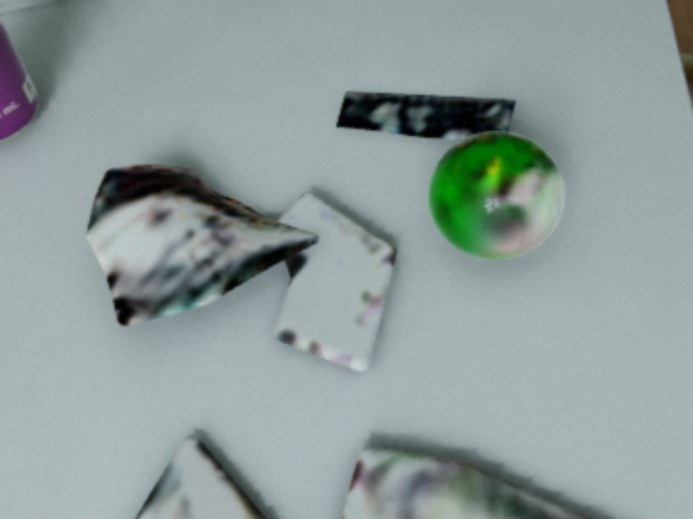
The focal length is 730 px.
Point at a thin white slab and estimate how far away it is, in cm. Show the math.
Pixel: (319, 299)
Opposite edges: (288, 269), (386, 294)
Size in pixels = √((386 - 288)² + (294 - 269)²) = 101 px
True size ≈ 5.3 cm
Distance = focal length · true size / size in pixels = 730 · 5.3 / 101 = 38.3 cm
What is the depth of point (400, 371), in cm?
34.0
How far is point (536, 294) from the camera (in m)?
0.359
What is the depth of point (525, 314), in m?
0.352
